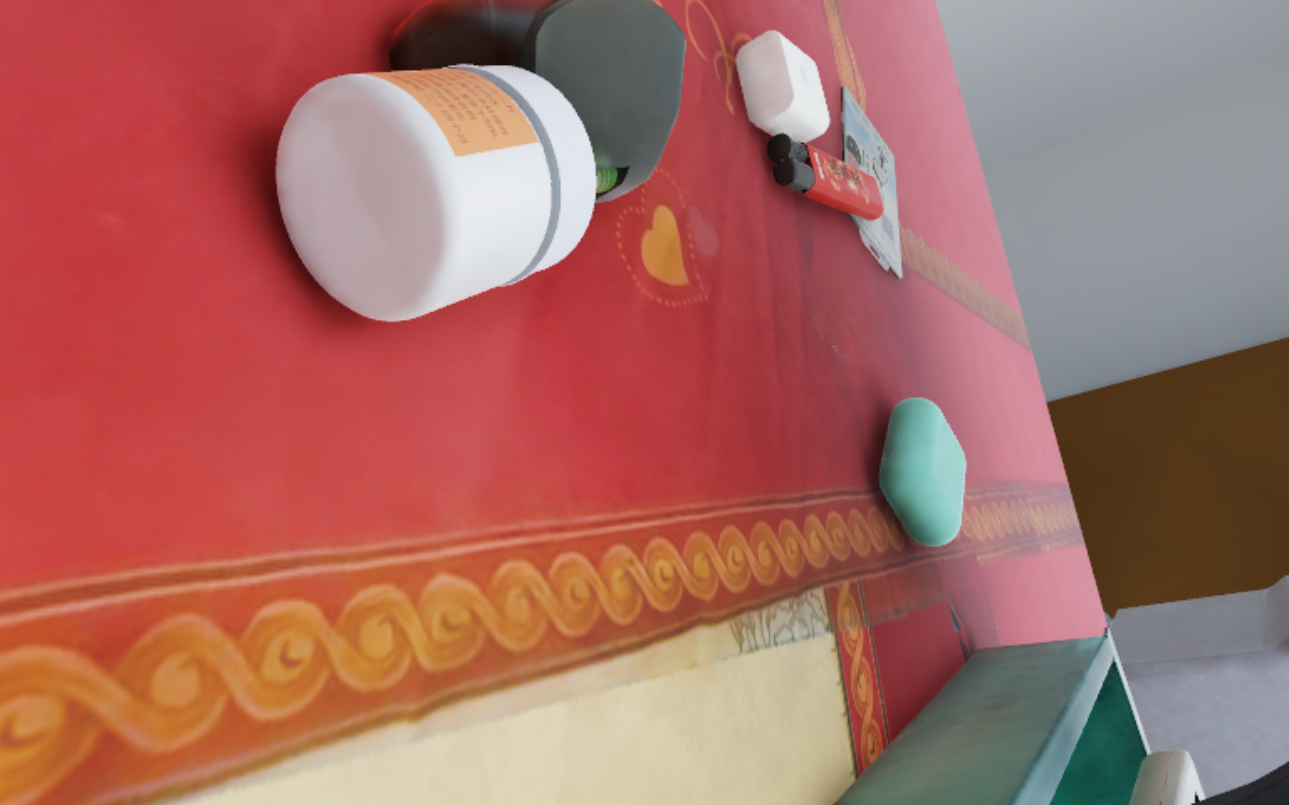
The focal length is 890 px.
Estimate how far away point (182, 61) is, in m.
0.15
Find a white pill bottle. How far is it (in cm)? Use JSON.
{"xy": [378, 205], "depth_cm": 14.6}
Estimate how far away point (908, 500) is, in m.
0.33
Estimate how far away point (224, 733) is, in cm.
12.8
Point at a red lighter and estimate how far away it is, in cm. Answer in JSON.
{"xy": [853, 197], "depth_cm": 37.5}
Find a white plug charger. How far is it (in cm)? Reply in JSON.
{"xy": [798, 88], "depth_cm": 33.4}
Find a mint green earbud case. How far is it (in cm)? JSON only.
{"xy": [915, 480], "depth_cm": 32.6}
